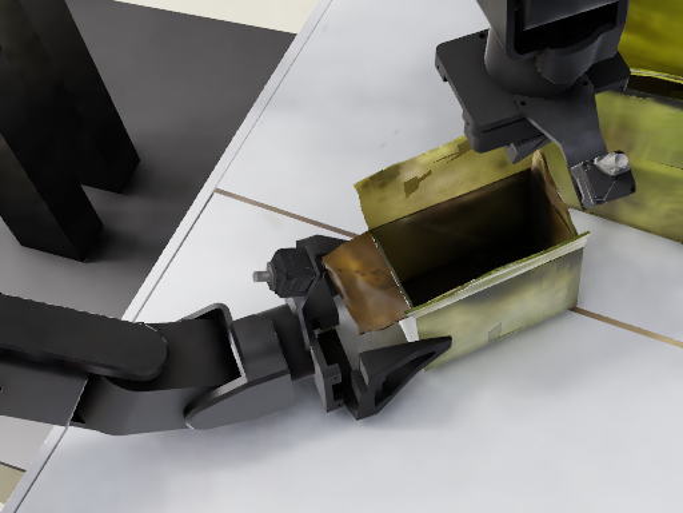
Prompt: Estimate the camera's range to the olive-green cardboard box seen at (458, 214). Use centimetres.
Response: About 77.5 centimetres.

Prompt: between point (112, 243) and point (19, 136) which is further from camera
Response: Point (112, 243).

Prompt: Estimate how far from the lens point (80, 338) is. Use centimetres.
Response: About 67.6 centimetres.

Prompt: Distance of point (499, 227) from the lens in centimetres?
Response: About 81.1 centimetres.

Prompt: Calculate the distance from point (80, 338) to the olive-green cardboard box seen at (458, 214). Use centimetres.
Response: About 29.2 centimetres.

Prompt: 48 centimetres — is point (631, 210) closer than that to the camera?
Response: No.

